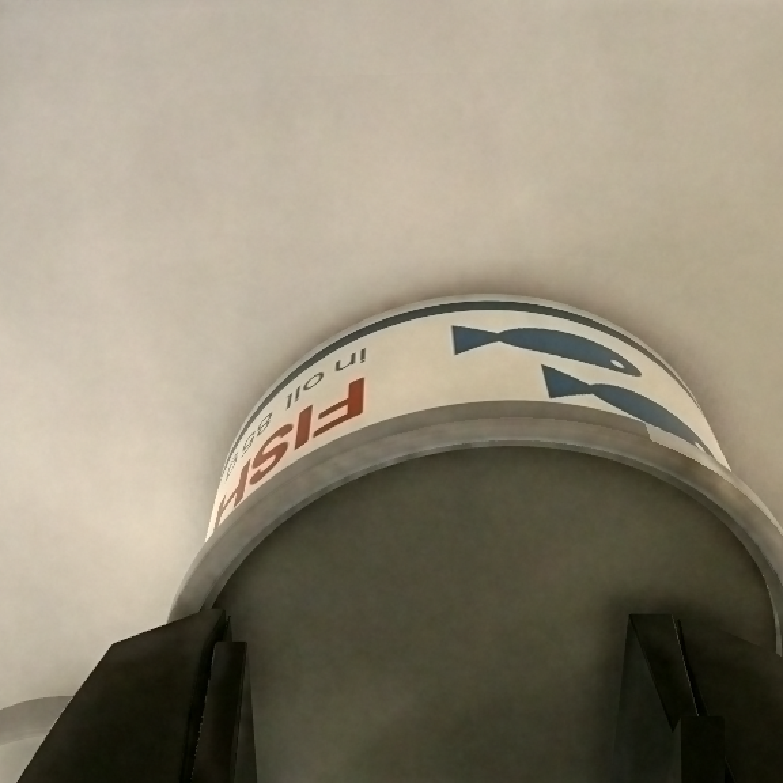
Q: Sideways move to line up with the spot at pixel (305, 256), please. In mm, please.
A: left: 14 mm
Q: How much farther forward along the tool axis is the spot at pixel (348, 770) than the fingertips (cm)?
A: 1.0 cm
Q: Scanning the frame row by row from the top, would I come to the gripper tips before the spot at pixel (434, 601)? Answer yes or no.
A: no
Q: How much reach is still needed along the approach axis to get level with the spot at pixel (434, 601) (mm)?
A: 10 mm
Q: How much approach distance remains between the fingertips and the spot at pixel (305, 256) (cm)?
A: 3.9 cm
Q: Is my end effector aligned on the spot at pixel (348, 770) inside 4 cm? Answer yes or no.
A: yes
